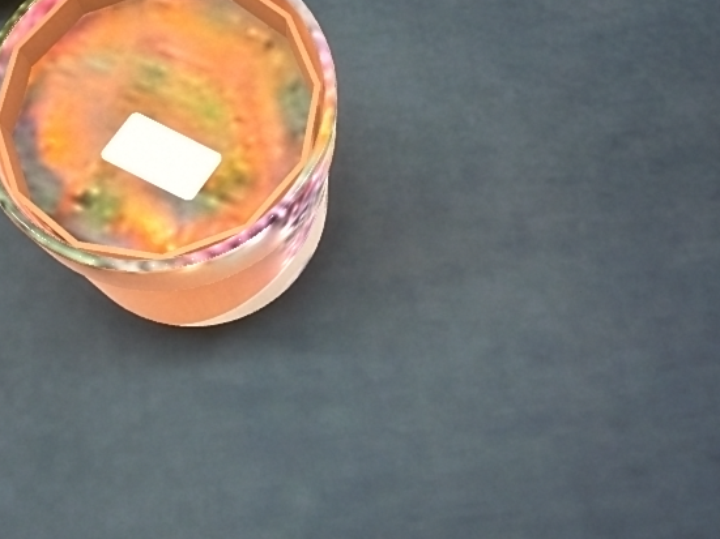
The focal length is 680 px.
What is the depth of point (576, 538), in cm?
19.1
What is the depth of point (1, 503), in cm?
20.3
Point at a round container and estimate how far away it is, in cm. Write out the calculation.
Pixel: (75, 7)
Edges: (5, 165), (309, 59)
Size in the image = sqrt((309 - 5)^2 + (165 - 59)^2) = 322 px
Actual size ≈ 7.7 cm
Distance from the camera = focal length * actual size / size in the image = 680 * 7.7 / 322 = 16.3 cm
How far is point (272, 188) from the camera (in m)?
0.162
